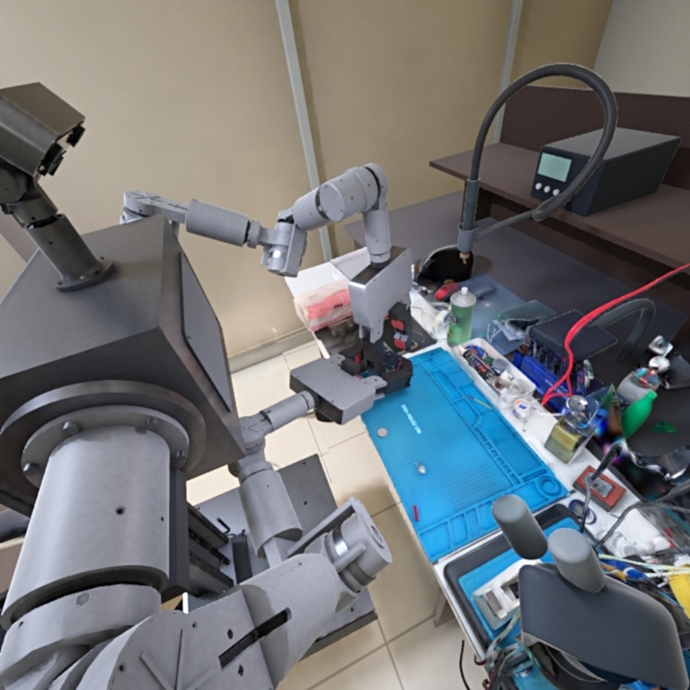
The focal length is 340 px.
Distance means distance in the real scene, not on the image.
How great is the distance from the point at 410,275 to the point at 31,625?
0.750m

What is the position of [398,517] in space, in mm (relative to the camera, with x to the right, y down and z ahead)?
(234, 756, 1470)

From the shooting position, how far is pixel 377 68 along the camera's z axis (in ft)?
5.204

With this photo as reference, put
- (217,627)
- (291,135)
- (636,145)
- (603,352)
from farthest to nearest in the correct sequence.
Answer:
(291,135) > (603,352) > (636,145) > (217,627)

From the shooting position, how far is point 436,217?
165.6cm

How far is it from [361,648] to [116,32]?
2.329 m

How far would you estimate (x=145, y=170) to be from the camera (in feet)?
4.742

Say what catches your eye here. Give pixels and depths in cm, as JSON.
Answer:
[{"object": "dark grey hose", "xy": [490, 114], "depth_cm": 71.8}, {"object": "green spray can", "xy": [455, 325], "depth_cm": 94.0}, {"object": "blue silicone repair mat", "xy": [449, 429], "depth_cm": 80.8}, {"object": "pink tissue pack", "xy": [331, 303], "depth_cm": 111.2}]

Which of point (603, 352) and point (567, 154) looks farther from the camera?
point (603, 352)

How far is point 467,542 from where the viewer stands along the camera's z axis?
62.9 cm

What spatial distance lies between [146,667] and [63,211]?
1.796 m

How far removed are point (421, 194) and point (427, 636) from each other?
7.104 feet

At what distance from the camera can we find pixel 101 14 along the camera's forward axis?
1146mm

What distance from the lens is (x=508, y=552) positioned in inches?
23.21

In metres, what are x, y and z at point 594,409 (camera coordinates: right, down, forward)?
(0.533, 0.137, 0.719)

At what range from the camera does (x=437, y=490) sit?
2.325 ft

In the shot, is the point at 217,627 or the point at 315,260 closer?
the point at 217,627

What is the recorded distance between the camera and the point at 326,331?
1132 mm
